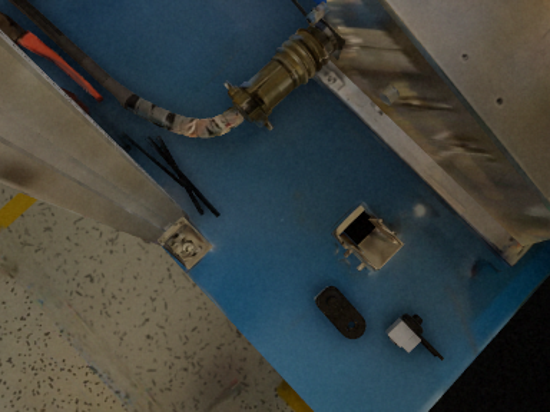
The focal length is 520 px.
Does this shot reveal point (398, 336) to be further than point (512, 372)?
No

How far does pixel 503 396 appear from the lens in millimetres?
1087

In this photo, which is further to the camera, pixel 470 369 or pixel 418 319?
pixel 470 369

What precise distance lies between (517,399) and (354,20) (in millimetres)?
972

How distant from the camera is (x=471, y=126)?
1.324ft

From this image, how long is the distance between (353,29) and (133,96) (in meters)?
0.216

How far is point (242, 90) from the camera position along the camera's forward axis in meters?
0.458

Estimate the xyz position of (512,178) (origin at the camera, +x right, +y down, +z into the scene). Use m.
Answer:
(0.188, -0.022, 0.415)

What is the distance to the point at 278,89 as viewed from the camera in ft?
1.495

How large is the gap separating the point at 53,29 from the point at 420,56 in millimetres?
362

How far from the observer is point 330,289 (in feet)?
1.554

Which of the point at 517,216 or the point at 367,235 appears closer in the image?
the point at 517,216

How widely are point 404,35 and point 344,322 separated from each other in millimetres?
252

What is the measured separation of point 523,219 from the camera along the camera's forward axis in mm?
451

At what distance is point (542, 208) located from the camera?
1.357ft

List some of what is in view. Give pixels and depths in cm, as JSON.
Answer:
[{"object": "metal machine", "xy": [463, 152], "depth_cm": 44.5}, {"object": "black white component", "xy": [408, 328], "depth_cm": 47.7}, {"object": "orange handled pliers", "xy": [37, 45], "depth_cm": 51.4}]

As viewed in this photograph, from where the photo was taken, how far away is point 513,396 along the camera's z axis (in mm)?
1087

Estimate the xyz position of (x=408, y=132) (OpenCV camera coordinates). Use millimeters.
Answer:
(128, -71, 497)
